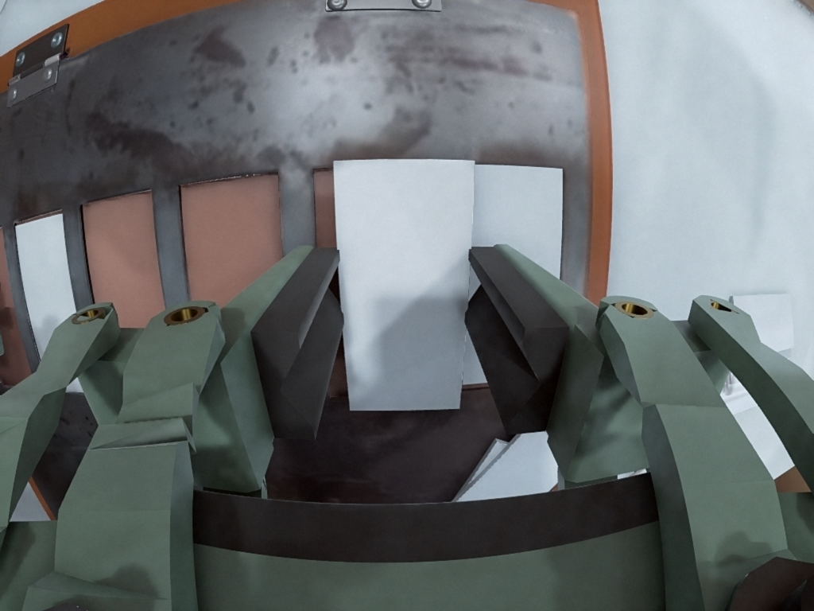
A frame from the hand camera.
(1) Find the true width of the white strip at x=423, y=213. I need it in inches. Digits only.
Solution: 1.4
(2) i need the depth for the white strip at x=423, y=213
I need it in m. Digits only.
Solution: 0.094
